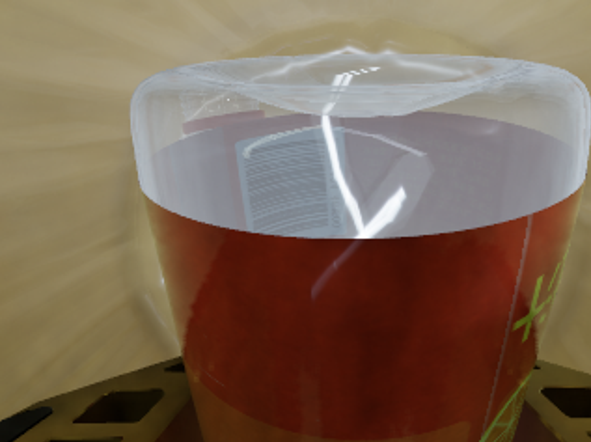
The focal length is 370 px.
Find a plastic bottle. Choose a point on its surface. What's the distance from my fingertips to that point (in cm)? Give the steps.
Where the fingertips would meet: at (353, 362), depth: about 9.0 cm
Plastic bottle: at (355, 293), depth: about 3.2 cm
Forward = object depth - fingertip depth = 3.2 - 9.0 = -5.8 cm
Right of the fingertips: about -0.2 cm
Down from the fingertips: about -3.3 cm
Distance = sqrt(forward^2 + right^2 + down^2) = sqrt((-5.8)^2 + (-0.2)^2 + (-3.3)^2) = 6.7 cm
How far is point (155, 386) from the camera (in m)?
0.067
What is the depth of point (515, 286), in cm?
3.6
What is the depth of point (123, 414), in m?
0.068
